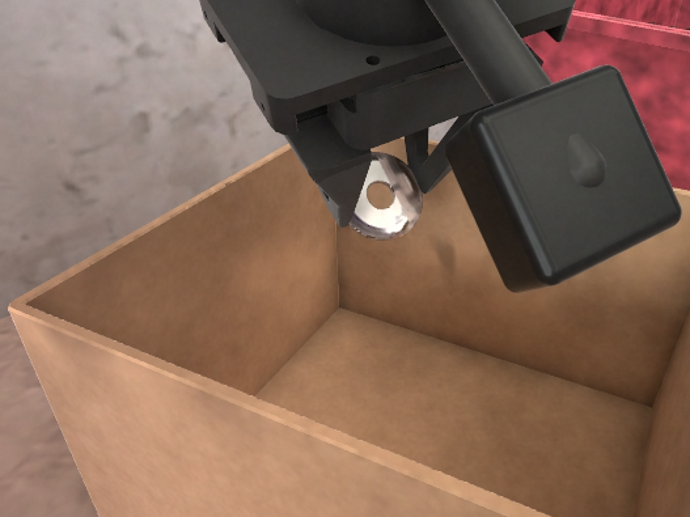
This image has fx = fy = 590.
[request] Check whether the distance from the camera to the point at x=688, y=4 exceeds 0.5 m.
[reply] yes
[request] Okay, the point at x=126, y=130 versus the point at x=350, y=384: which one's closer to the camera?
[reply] The point at x=350, y=384 is closer.
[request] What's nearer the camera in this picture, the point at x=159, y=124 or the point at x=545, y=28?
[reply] The point at x=545, y=28 is in front.
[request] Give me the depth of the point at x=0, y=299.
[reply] That's 0.415 m.
